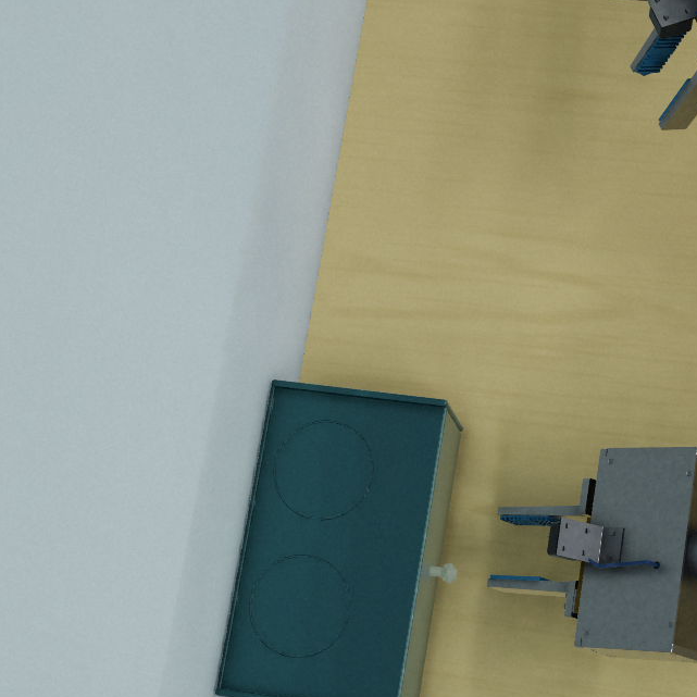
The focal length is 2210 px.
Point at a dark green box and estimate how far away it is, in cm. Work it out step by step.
Position in the image: (373, 508)
Opposite edges: (243, 535), (456, 574)
Size in the image = √((456 − 243)² + (574 − 535)²) = 217 px
Actual size ≈ 16.3 cm
Distance from the camera = focal length × actual size / size in the image = 2210 × 16.3 / 217 = 166.0 cm
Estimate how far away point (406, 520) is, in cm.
165.0
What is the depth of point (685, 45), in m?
1.791
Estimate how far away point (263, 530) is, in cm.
166.9
